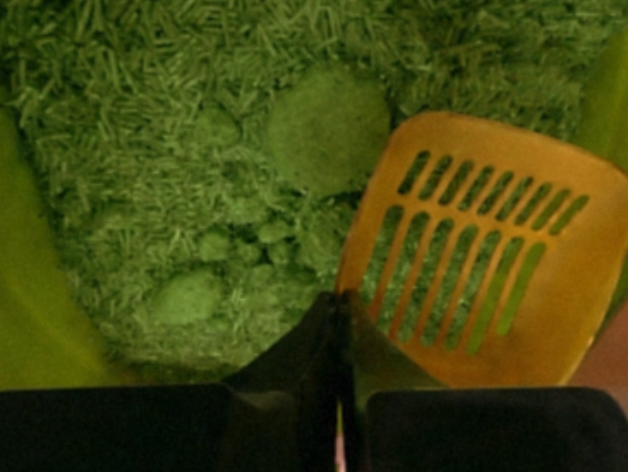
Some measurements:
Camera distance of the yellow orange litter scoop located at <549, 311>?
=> roughly 0.160 m
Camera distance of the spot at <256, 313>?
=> roughly 0.236 m
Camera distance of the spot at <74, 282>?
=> roughly 0.223 m
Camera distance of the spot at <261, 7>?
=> roughly 0.141 m
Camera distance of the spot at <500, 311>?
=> roughly 0.167 m
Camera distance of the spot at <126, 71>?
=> roughly 0.150 m
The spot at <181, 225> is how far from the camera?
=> roughly 0.202 m
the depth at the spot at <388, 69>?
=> roughly 0.150 m
